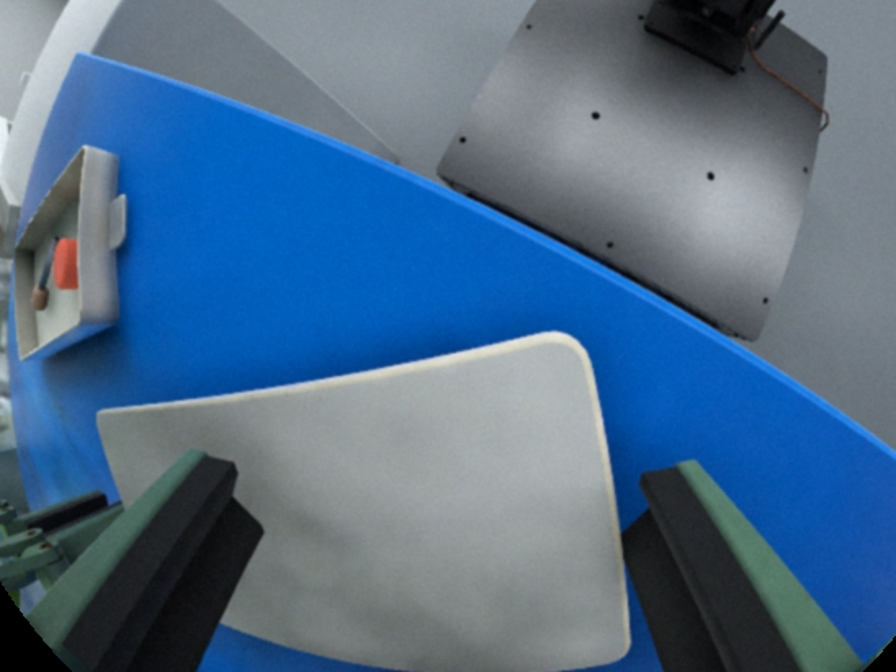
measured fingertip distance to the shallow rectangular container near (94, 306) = 7in
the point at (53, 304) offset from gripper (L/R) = Left: 11in
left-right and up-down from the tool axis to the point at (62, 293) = Left: 10in / up: 1in
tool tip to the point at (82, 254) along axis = 2in
